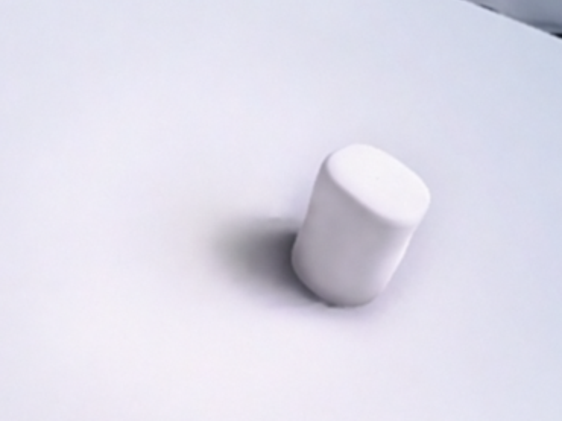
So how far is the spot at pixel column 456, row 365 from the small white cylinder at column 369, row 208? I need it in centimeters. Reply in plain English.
About 3.5 centimetres, straight-line.
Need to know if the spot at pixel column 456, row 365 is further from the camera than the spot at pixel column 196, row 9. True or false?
false
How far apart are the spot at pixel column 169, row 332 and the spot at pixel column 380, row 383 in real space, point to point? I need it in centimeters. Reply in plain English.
roughly 3.8 centimetres
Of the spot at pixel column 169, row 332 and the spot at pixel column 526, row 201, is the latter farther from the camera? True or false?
true
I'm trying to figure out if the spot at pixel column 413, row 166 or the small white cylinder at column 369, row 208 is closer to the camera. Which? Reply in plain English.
Should be the small white cylinder at column 369, row 208.
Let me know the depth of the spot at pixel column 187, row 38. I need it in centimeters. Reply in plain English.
17.6 centimetres from the camera.
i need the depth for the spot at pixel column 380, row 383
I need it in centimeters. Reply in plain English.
I'd say 11.1 centimetres.
